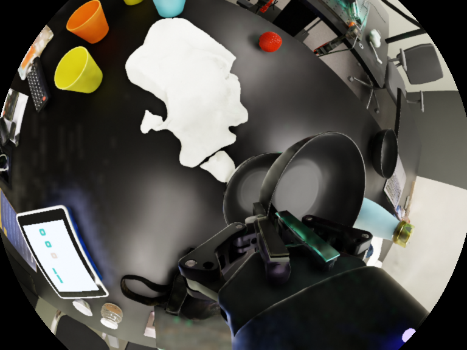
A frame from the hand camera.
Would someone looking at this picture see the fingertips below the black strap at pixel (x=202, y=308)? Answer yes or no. No
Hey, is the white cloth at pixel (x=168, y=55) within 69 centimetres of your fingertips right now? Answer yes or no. Yes
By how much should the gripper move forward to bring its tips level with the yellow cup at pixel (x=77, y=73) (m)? About 0.067 metres
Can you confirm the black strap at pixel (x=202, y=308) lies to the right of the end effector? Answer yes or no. No
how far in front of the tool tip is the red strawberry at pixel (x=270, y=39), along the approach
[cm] About 12.6 centimetres
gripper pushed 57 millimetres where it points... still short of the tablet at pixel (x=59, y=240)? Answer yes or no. No
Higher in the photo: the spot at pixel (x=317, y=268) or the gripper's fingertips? The gripper's fingertips
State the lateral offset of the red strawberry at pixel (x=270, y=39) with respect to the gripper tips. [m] Right 0.048 metres
